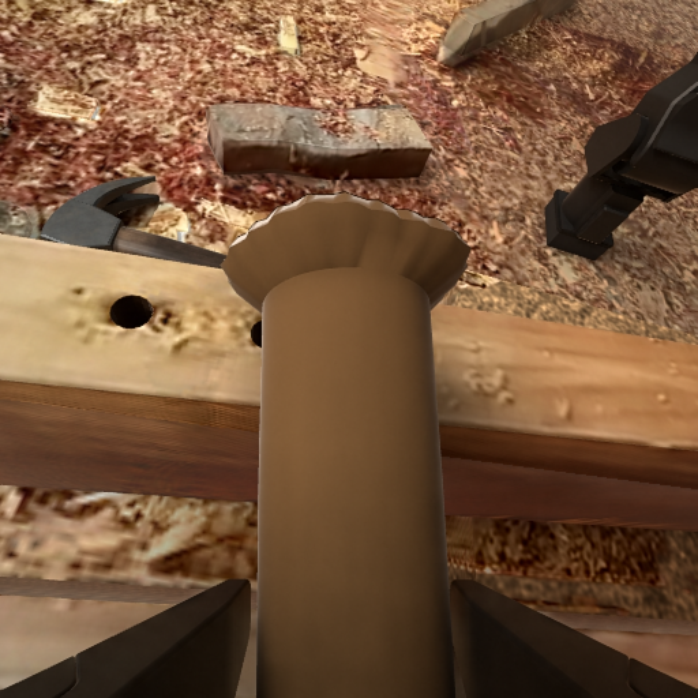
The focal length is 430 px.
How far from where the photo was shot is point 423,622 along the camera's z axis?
6.2 cm

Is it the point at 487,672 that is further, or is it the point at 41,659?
the point at 41,659

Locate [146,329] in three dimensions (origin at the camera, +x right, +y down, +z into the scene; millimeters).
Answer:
(-55, -5, 117)

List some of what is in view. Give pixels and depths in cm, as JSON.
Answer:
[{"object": "pale wood chip", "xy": [291, 44], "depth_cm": 53.0}, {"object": "wide chisel", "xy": [359, 592], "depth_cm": 6.0}, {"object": "weathered wood block", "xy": [366, 145], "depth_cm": 42.4}]

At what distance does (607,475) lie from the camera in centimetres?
14.7

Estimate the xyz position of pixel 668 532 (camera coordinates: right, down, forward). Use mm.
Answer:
(219, 126, 297)

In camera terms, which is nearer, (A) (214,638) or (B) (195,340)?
(A) (214,638)

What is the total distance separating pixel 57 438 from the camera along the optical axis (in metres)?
0.138

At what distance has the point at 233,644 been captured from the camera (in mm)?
69

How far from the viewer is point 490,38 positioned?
65.8cm

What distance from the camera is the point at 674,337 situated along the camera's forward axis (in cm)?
38.8

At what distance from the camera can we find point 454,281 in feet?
0.302

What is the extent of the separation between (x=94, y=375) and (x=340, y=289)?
72mm

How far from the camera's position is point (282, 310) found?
0.262ft

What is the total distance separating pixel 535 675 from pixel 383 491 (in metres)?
0.028

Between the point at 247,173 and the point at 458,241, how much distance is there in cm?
39.0

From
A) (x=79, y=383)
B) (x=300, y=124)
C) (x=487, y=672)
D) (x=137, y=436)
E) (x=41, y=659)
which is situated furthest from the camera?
(x=300, y=124)

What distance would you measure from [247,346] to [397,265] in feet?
0.189
